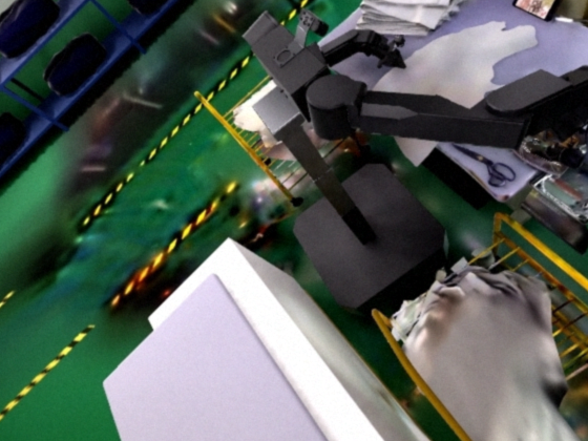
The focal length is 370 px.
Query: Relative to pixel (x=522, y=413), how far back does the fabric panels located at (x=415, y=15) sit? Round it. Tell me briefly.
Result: 41 centimeters, approximately.
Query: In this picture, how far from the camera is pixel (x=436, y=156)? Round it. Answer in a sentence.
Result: Its depth is about 208 centimeters.
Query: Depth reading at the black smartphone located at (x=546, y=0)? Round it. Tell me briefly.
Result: 125 centimeters.
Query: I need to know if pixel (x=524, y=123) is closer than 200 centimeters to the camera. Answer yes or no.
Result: Yes.
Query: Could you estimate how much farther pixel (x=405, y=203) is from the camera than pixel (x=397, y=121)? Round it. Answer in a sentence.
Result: Pixel (x=405, y=203) is 102 centimeters farther back.
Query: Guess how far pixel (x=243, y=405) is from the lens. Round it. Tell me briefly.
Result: 121 centimeters from the camera.
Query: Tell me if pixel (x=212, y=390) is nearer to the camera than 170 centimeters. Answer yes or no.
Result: Yes.
